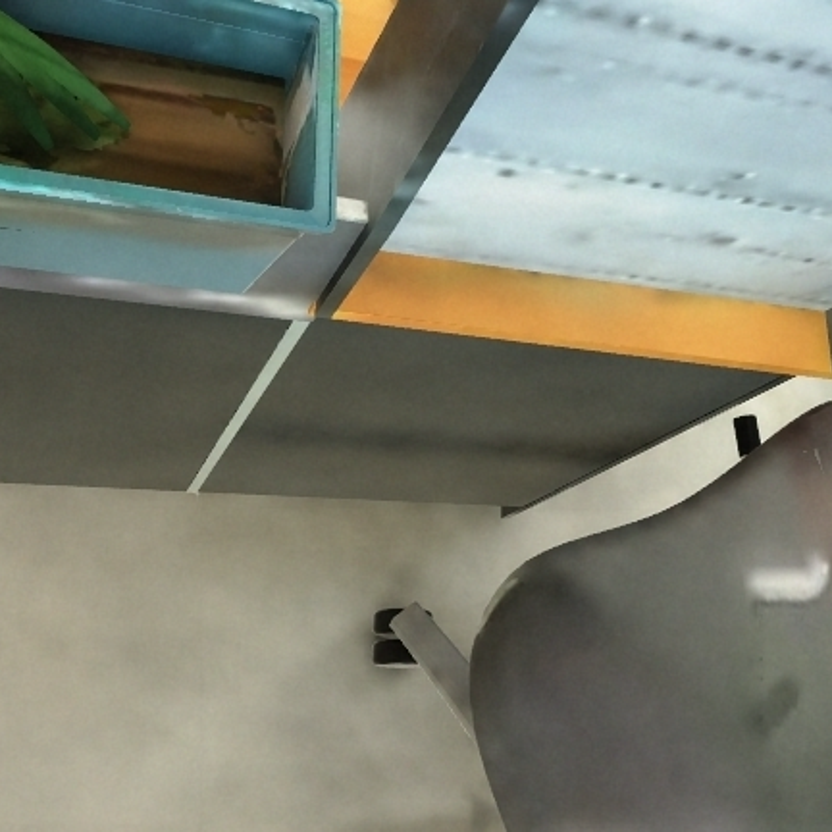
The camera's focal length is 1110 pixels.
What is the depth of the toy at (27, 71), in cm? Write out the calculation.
Actual size ≈ 2.5 cm
Edge pixels: (2, 97), (51, 47)
Apparent size = √((51 − 2)² + (97 − 47)²) = 70 px
Distance from the camera = focal length × actual size / apparent size = 1110 × 2.5 / 70 = 39.6 cm
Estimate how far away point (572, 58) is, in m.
0.439
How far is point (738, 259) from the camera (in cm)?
64.0
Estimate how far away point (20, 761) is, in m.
0.964
